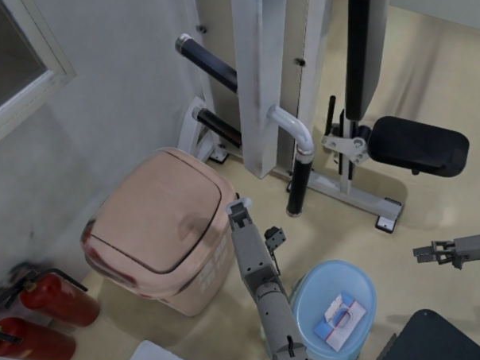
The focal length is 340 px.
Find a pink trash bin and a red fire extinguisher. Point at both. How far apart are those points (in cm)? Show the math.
Pink trash bin: at (148, 238), depth ≈ 103.2 cm
Red fire extinguisher: at (45, 293), depth ≈ 118.2 cm
Gap across the image ≈ 46.7 cm
Depth gap = 118.2 - 103.2 = 15.0 cm
Straight-line distance = √(gap across the image² + depth gap²) = √(46.7² + 15.0²) = 49.0 cm
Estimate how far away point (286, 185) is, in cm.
190.7
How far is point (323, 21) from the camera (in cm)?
108.5
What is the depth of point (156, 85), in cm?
153.9
